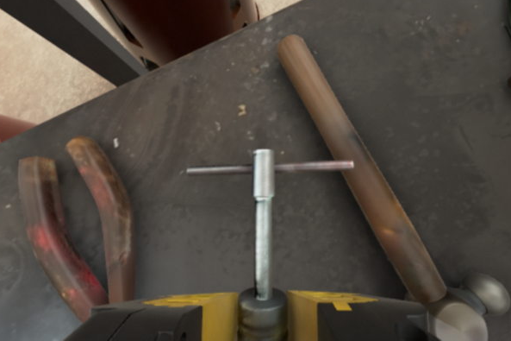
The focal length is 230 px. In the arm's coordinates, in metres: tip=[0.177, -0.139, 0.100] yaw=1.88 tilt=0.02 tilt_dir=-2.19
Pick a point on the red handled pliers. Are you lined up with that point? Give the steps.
Red handled pliers: at (46, 212)
Spot straight below the gripper: (264, 267)
Gap right in the image ≈ -0.146 m
Gap up in the image ≈ 0.040 m
Image right, in the arm's axes = (cos(yaw), sin(yaw)) = (cos(1.88), sin(1.88)) = (-0.304, 0.953)
Image up, in the arm's axes = (-sin(yaw), cos(yaw)) = (-0.953, -0.304)
Move = gap right * image right + gap up * image up = -0.146 * (-0.304, 0.953) + 0.040 * (-0.953, -0.304) = (0.006, -0.151) m
Goal = tip + move = (0.177, -0.139) + (0.006, -0.151) = (0.183, -0.290) m
Length of the move = sqrt(0.006^2 + (-0.151)^2) = 0.151 m
Lined up (within 0.02 m)? 0.151 >= 0.02, so no
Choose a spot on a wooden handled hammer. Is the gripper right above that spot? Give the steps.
Wooden handled hammer: at (459, 321)
Spot straight below the gripper: (264, 267)
Gap right in the image ≈ 0.110 m
Gap up in the image ≈ -0.017 m
Image right, in the arm's axes = (cos(yaw), sin(yaw)) = (cos(1.88), sin(1.88)) = (-0.304, 0.953)
Image up, in the arm's axes = (-sin(yaw), cos(yaw)) = (-0.953, -0.304)
Move = gap right * image right + gap up * image up = 0.110 * (-0.304, 0.953) + (-0.017) * (-0.953, -0.304) = (-0.017, 0.110) m
Goal = tip + move = (0.177, -0.139) + (-0.017, 0.110) = (0.160, -0.029) m
Length of the move = sqrt((-0.017)^2 + 0.110^2) = 0.111 m
Lined up (within 0.02 m)? 0.111 >= 0.02, so no
